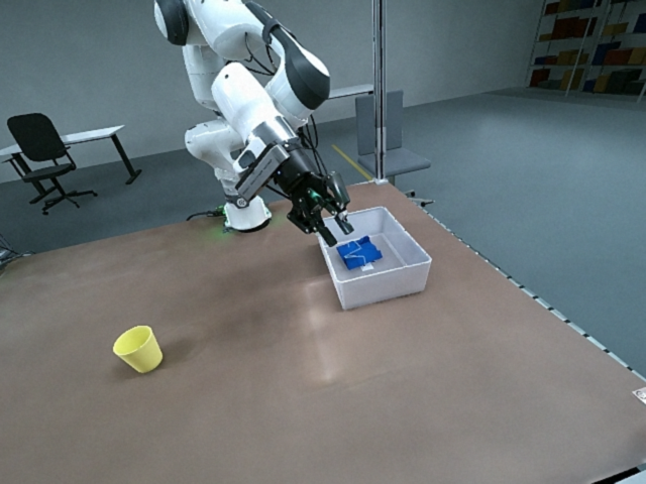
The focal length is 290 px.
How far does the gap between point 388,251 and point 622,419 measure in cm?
58.6

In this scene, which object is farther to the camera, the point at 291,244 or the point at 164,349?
the point at 291,244

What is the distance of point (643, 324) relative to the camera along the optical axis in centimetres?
140.1

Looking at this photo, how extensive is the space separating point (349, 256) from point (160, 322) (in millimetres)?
553

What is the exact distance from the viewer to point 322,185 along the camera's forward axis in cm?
48.7

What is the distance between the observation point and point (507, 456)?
0.44 meters

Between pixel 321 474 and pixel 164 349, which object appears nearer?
pixel 321 474

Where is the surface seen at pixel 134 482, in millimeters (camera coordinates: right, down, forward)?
(-313, 400, 474)

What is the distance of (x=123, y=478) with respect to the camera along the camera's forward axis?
481mm

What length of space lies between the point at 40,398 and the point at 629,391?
3.812ft

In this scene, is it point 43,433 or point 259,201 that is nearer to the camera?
point 43,433

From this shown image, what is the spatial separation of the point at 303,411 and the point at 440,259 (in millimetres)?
565

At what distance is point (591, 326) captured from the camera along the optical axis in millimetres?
1426

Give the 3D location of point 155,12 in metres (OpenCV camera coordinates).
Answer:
(-0.388, -0.533, 0.662)

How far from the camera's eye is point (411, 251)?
0.80m

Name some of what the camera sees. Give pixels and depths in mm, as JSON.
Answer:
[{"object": "yellow cup", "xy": [132, 346], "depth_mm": 657}, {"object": "blue cloth", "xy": [367, 250], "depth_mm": 868}]

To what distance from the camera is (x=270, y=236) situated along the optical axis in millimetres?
1081

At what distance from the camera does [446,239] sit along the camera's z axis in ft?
3.04
